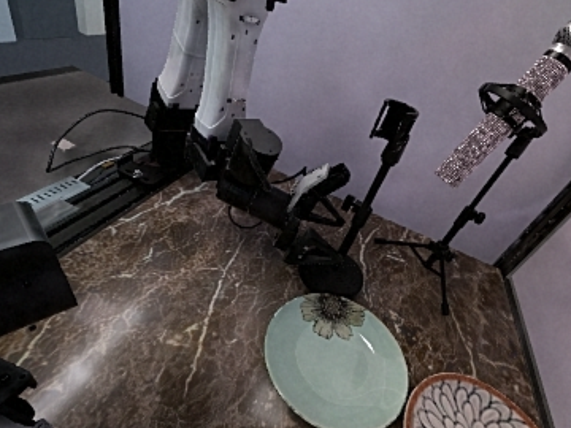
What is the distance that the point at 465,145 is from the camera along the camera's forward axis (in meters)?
0.43

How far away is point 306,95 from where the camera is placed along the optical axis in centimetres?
72.6

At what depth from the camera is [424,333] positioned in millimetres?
506

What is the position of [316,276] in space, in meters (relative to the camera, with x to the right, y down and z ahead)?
(0.052, 0.103, 0.522)

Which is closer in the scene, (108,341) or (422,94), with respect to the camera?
(108,341)

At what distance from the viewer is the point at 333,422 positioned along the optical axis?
0.35 m

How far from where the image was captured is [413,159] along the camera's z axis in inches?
27.95

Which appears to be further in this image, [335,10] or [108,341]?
[335,10]

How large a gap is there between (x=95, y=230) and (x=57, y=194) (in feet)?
0.34

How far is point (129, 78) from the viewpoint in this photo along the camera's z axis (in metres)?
0.86

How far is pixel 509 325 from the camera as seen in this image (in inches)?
22.50

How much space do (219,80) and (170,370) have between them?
1.177 ft

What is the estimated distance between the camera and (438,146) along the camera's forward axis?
680 mm

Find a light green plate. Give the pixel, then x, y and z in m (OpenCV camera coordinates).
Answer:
(337, 341), at (0.074, 0.182, 0.448)

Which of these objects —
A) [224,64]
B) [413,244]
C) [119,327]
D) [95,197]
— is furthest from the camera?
[413,244]

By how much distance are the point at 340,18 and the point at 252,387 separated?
637 mm

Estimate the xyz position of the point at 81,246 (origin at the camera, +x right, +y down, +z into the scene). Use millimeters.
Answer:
(-286, 49, 481)

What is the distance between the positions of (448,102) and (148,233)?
59.3cm
